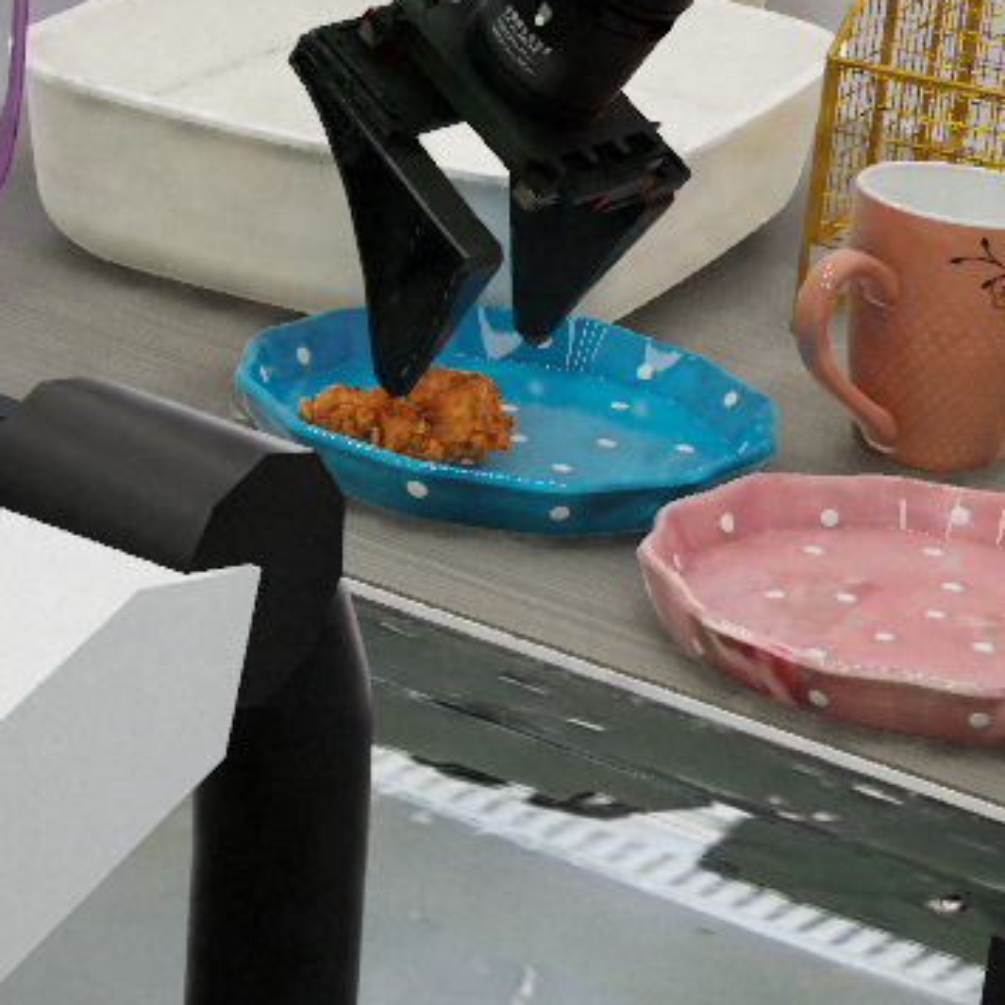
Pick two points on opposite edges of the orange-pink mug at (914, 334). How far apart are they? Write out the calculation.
Physical span ≈ 12.0 cm
Opposite edges: (874, 456), (971, 167)
Span in the image = sqrt((971 - 874)^2 + (456 - 167)^2) = 305 px
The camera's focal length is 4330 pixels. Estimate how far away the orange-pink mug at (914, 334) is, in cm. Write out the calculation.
Depth = focal length * physical span / span in the image = 4330 * 12.0 / 305 = 170.4 cm
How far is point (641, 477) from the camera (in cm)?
150.7
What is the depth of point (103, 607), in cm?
58.8
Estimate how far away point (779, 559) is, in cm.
149.9
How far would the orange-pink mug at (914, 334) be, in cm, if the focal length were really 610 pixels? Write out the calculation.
Depth = focal length * physical span / span in the image = 610 * 12.0 / 305 = 24.0 cm
